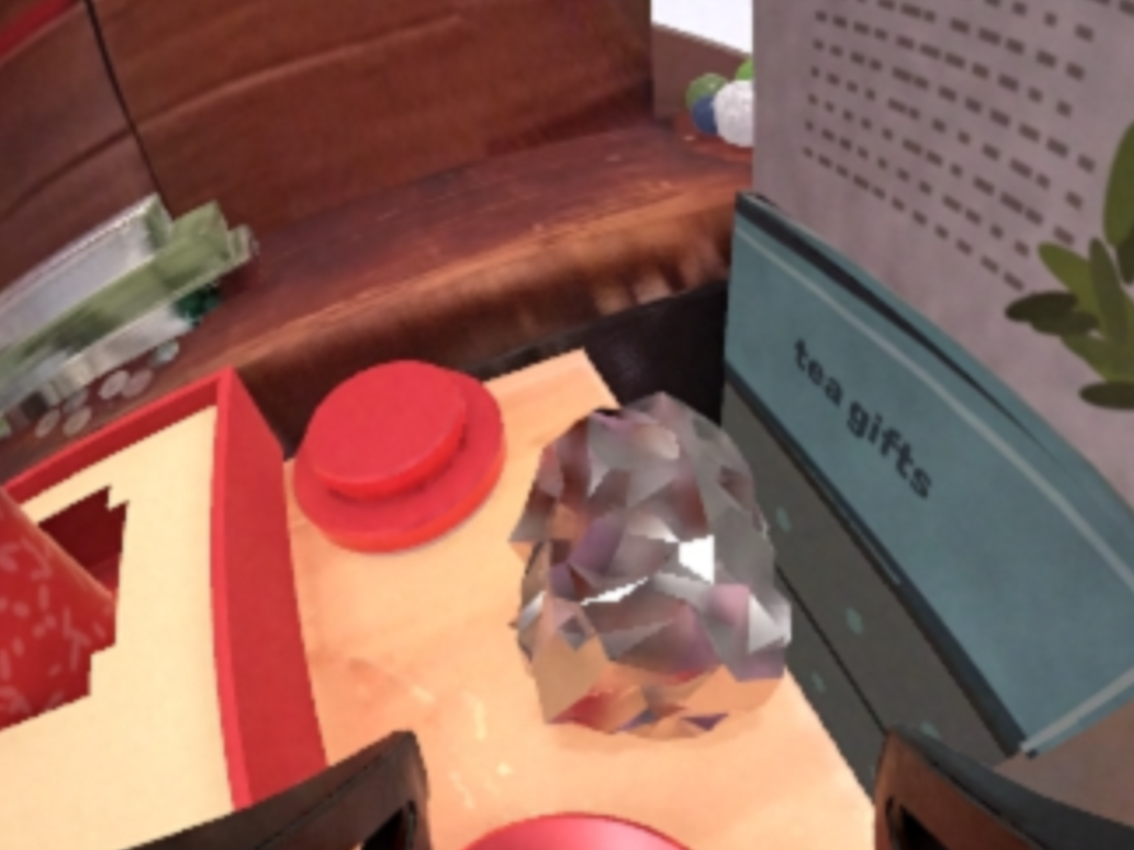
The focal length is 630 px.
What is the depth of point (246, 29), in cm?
28.6
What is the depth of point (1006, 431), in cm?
21.4
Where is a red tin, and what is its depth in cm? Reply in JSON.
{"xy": [22, 634], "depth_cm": 14.0}
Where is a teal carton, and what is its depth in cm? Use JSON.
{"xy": [960, 501], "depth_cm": 25.3}
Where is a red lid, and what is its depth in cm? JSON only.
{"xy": [358, 459], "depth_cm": 22.0}
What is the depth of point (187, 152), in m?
0.323
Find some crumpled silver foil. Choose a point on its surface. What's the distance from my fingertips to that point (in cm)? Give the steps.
Where the fingertips would meet: at (647, 773), depth ≈ 9.2 cm
Crumpled silver foil: at (603, 561), depth ≈ 15.6 cm
Ahead = object depth - fingertip depth = 15.6 - 9.2 = 6.4 cm
Right of the fingertips ≈ -1.0 cm
Down from the fingertips ≈ -2.6 cm
Straight-line distance = √(ahead² + right² + down²) = √(6.4² + (-1.0)² + (-2.6)²) = 7.0 cm
